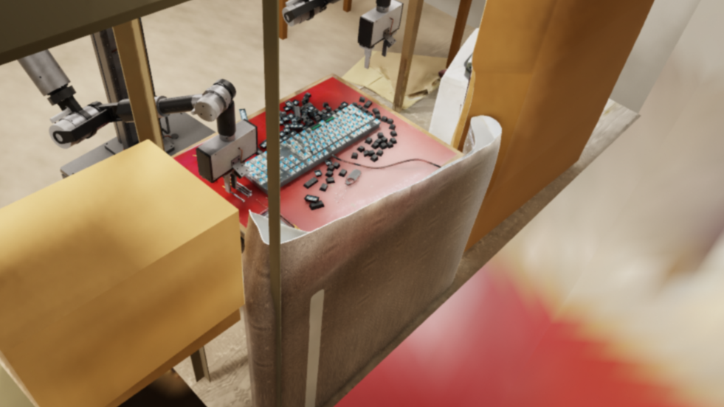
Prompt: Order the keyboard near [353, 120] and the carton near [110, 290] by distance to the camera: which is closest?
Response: the carton

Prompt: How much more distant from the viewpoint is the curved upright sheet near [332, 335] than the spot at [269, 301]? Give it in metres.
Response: 0.36 meters

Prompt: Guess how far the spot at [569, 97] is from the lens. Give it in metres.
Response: 2.12 meters

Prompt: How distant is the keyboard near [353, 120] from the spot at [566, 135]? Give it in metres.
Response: 1.13 meters

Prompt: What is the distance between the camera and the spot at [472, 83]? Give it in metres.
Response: 1.88 meters

